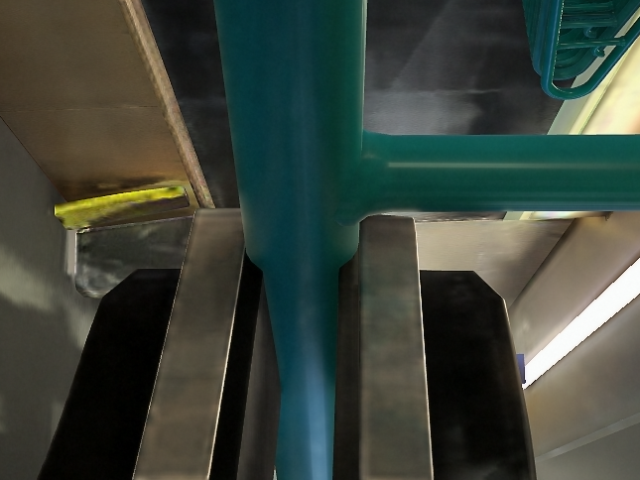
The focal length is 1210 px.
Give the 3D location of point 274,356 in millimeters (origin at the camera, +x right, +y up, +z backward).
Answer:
(-4, -10, -104)

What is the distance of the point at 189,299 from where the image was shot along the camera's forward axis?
0.295ft

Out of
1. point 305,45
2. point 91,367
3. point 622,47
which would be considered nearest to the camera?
point 305,45

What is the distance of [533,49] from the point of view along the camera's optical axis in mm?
919

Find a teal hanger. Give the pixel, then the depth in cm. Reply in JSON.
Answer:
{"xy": [551, 35], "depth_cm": 86.5}

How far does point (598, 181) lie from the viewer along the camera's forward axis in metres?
0.09

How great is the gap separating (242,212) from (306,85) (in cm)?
2.0

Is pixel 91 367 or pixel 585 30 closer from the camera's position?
pixel 91 367

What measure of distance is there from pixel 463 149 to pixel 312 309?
2.0cm

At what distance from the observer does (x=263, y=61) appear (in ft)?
0.23

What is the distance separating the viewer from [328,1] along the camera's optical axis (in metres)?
0.07

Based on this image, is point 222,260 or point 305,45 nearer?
point 305,45

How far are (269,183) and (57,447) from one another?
0.02 metres

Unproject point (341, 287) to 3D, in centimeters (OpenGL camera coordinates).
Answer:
(0.2, -0.4, -9.1)

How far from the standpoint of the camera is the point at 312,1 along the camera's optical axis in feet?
0.21

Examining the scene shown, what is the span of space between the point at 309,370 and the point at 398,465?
0.113 ft

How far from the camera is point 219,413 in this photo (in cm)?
7.9

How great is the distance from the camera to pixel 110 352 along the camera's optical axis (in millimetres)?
91
